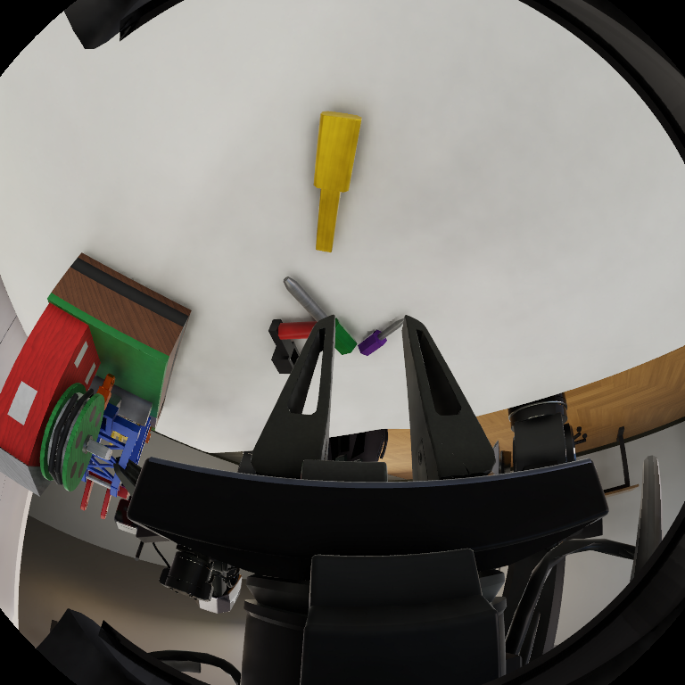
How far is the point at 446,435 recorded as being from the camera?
7.3cm

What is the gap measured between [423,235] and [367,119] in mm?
65

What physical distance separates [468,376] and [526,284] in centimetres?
11.7

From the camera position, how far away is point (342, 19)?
0.202ft

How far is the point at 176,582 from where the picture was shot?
0.821ft

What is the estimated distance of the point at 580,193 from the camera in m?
0.099

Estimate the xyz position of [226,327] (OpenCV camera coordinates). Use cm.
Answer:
(-9.6, -1.2, 23.7)

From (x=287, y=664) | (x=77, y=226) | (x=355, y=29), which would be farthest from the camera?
(x=77, y=226)

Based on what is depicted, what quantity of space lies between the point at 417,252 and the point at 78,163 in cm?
21.7

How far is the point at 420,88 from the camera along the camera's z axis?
3.24 inches

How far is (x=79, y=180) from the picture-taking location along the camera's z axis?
119 millimetres

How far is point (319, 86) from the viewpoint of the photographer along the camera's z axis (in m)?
0.087

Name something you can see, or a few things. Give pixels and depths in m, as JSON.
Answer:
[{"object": "yellow stepped peg", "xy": [335, 171], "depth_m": 0.111}]

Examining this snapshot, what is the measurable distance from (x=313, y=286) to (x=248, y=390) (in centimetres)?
20.6

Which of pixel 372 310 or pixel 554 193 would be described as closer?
pixel 554 193

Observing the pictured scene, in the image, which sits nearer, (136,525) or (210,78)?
(210,78)

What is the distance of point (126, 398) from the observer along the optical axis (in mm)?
276

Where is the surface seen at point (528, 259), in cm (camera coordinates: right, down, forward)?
(10.3, -4.6, 14.0)
